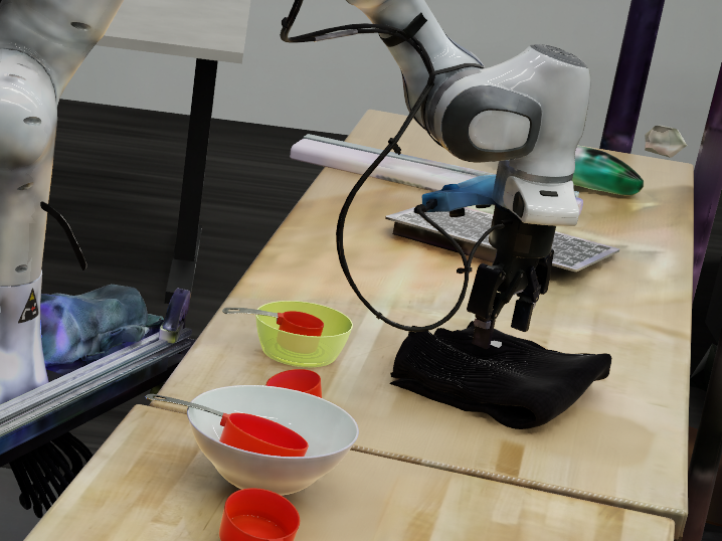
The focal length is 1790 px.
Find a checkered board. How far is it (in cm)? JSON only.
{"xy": [579, 251], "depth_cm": 261.6}
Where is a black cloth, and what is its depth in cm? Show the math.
Position in the image: (512, 397)
Opposite edges: (398, 351), (581, 395)
Size in pixels = √((581 - 398)² + (395 - 351)²) = 188 px
Physical size ≈ 21.9 cm
Distance = focal length · physical size / size in pixels = 1790 · 21.9 / 188 = 208.5 cm
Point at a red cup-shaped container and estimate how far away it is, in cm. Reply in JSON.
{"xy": [262, 440], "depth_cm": 176.5}
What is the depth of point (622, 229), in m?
2.810
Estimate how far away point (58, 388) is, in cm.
204.6
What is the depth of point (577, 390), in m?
2.081
